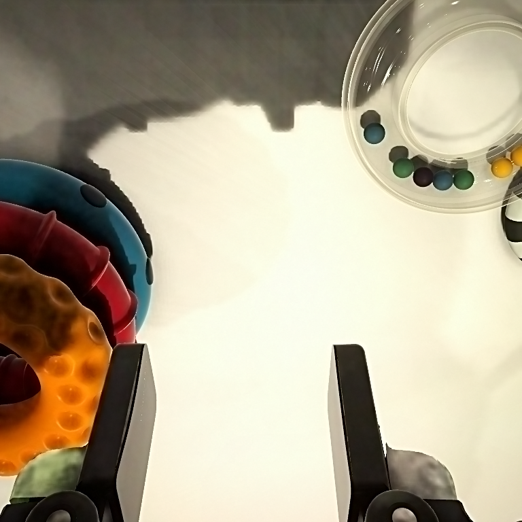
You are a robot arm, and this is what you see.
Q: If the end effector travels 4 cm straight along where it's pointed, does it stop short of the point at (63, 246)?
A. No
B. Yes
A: B.
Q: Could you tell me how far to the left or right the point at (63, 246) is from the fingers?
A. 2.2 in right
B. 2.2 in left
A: B.
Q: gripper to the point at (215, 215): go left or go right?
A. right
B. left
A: B.
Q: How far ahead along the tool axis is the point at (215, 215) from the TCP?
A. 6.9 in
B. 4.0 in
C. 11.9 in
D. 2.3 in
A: B.
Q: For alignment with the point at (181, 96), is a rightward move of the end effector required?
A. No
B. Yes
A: A.
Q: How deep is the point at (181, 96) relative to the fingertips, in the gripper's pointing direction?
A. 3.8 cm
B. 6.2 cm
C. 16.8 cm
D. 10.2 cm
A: D.
